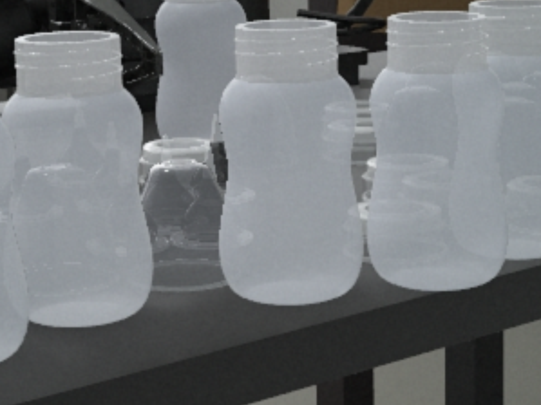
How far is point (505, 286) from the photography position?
662mm

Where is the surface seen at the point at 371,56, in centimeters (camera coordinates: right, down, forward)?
(7.9, -11.3, 131.5)

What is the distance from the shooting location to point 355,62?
3.796 ft

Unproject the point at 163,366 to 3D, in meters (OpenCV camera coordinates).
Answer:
(-0.035, 0.054, 0.559)

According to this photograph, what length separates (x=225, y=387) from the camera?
57.7 cm

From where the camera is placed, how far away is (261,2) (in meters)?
1.113

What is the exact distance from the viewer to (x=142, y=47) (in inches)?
36.59

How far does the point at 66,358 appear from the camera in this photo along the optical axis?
559mm

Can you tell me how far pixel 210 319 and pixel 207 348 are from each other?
0.115 ft

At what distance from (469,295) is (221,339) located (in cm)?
11.8

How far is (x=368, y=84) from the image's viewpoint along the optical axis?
1170 millimetres

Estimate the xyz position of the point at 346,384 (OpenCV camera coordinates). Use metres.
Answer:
(0.072, 0.173, 1.615)

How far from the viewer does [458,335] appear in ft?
2.129

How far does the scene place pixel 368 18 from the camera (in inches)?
44.84

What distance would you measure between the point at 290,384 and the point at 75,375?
3.50 inches

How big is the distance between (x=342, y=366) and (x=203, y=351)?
0.069 meters
